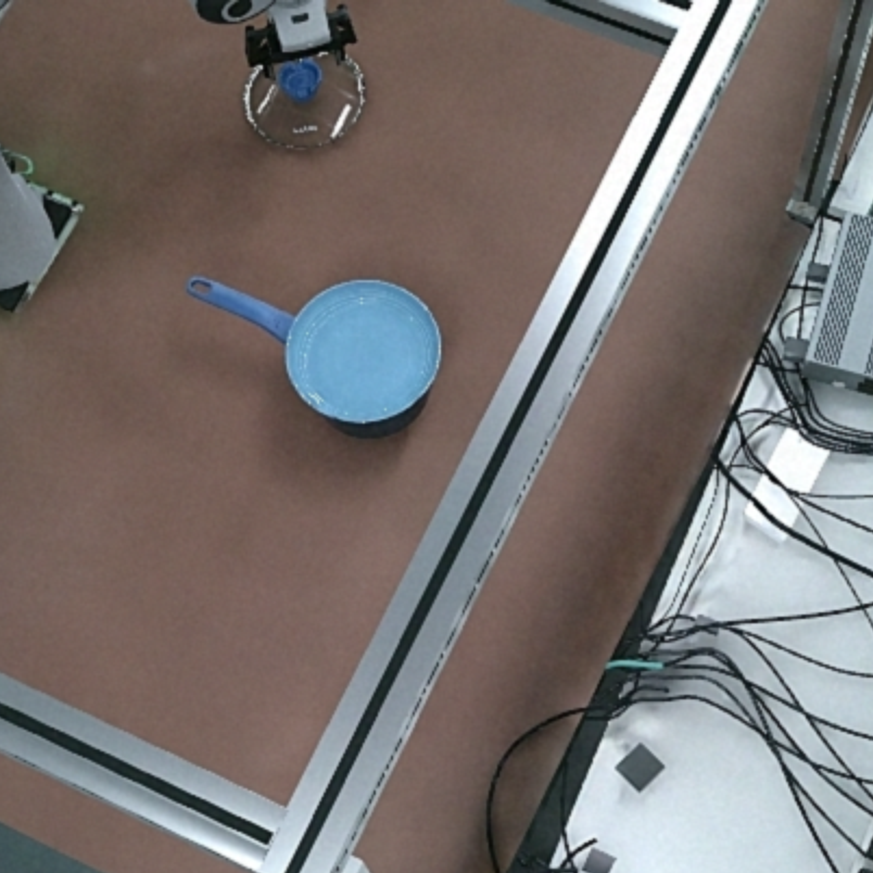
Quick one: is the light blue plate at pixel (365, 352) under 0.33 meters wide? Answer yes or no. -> Yes.
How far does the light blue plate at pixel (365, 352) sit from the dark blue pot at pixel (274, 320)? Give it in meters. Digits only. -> 0.13
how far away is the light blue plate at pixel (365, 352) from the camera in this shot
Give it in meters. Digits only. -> 2.32
